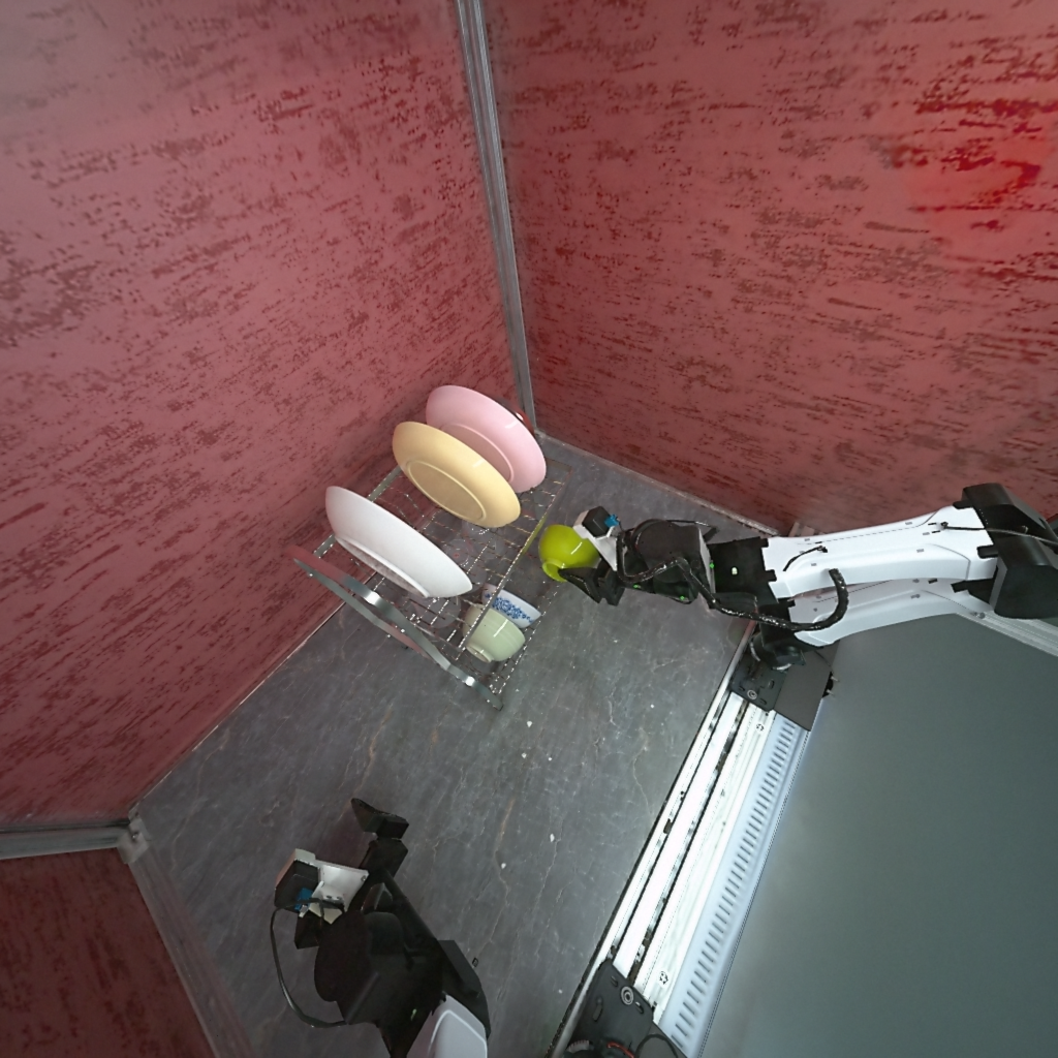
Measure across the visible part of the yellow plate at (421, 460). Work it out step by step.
Actual span: about 18.4 cm
Edge pixels: (393, 433), (514, 519)
Apparent span = sqrt((514 - 393)^2 + (519 - 433)^2) = 148 px
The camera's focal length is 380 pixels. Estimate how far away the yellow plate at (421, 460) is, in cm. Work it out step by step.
Depth = focal length * actual span / apparent span = 380 * 18.4 / 148 = 47.2 cm
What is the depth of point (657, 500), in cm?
91.4
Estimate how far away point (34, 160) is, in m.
0.330
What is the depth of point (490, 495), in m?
0.457
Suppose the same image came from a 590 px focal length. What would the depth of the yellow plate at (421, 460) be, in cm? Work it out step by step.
Depth = focal length * actual span / apparent span = 590 * 18.4 / 148 = 73.4 cm
